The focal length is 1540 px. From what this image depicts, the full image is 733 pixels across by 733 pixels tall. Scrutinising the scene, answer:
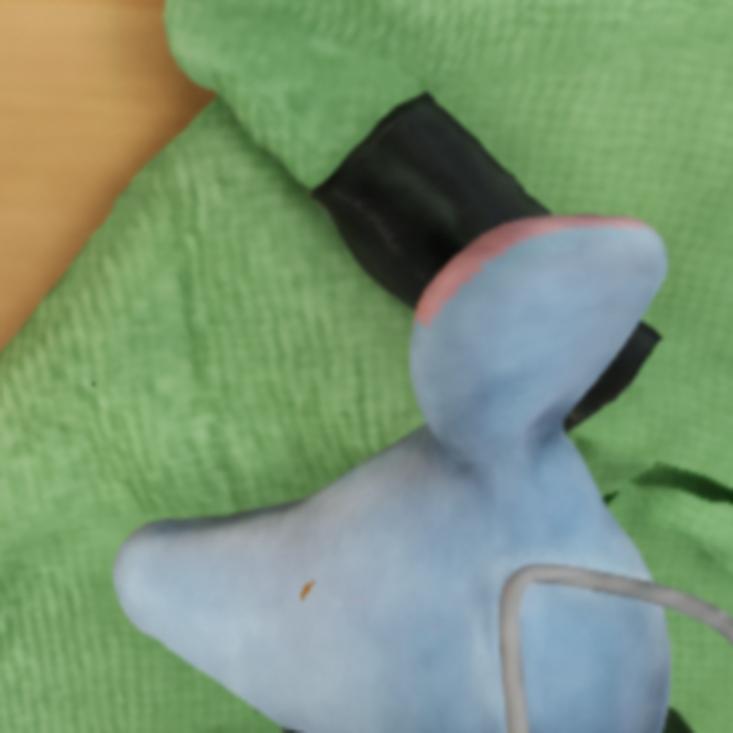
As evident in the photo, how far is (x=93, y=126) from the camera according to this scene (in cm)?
20.2

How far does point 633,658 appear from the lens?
0.453ft

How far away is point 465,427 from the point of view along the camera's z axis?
13.9cm

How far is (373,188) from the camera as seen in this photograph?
7.77 inches

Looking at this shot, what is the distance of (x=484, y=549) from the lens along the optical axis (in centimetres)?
13.8

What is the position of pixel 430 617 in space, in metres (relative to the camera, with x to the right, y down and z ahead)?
(0.006, 0.022, 0.136)

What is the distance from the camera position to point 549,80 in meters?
0.20

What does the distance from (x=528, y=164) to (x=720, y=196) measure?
25mm

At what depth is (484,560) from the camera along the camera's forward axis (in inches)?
5.42

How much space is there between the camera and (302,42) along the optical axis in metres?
0.19

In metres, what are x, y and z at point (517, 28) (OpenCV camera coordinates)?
(0.018, -0.041, 0.195)

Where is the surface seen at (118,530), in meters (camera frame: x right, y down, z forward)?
(-0.036, 0.024, 0.221)

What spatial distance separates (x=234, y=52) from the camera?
7.55 inches
